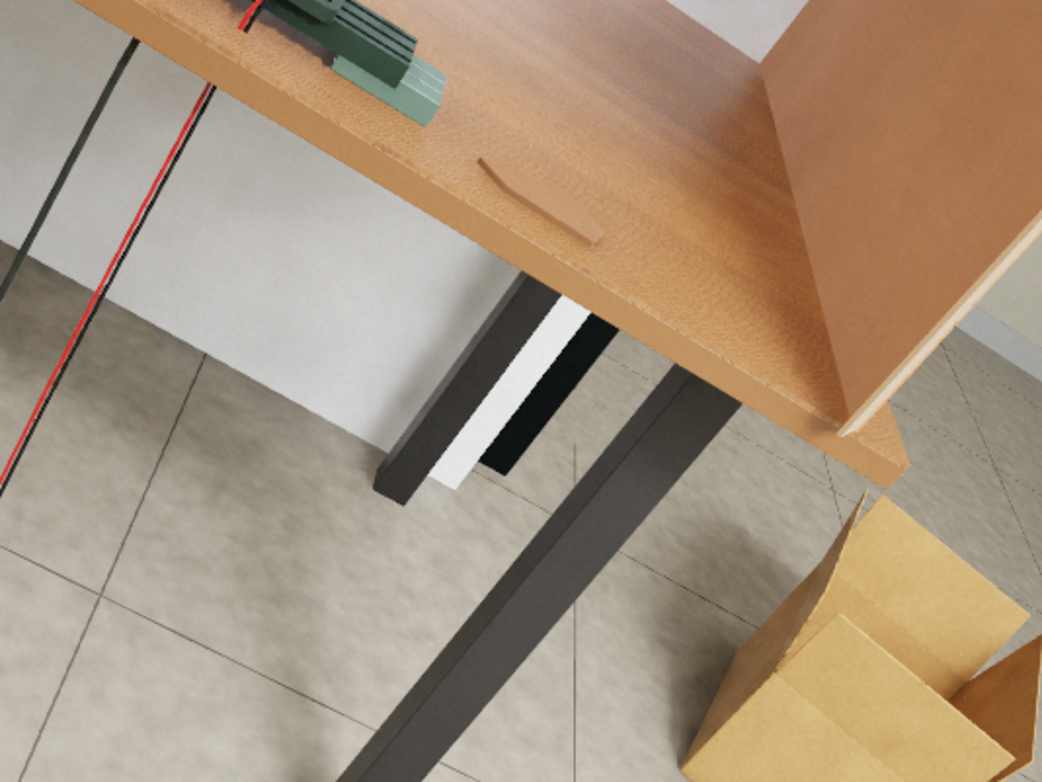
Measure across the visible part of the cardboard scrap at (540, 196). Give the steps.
True size ≈ 10.1 cm
Opposite edges: (481, 158), (602, 235)
Size in pixels = sqrt((602 - 481)^2 + (235 - 158)^2) = 143 px
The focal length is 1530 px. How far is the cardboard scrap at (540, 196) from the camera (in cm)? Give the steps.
Distance from the camera = focal length * true size / size in pixels = 1530 * 10.1 / 143 = 108.1 cm
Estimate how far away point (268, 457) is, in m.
1.972
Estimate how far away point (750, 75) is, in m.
1.778
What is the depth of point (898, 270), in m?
1.173
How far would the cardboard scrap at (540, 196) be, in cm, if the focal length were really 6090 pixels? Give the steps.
Distance from the camera = focal length * true size / size in pixels = 6090 * 10.1 / 143 = 430.1 cm
